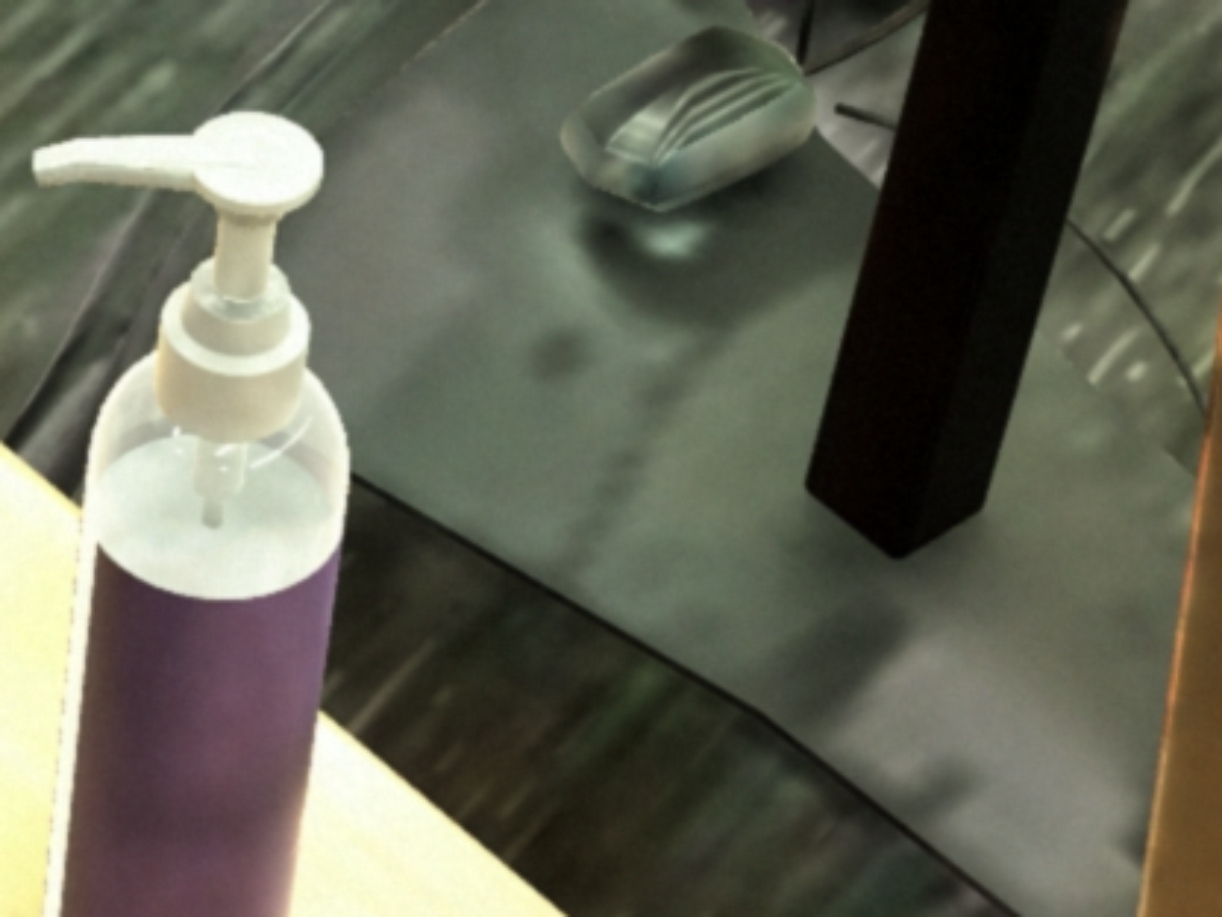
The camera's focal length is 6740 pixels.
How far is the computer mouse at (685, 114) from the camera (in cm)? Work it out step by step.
Actual size: about 5.5 cm
Edge pixels: (652, 58), (728, 184)
Apparent size = sqrt((728 - 652)^2 + (184 - 58)^2) = 147 px
Depth = focal length * actual size / apparent size = 6740 * 5.5 / 147 = 252.2 cm
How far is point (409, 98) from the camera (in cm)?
256.3
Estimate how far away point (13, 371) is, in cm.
277.5
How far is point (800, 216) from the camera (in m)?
2.55
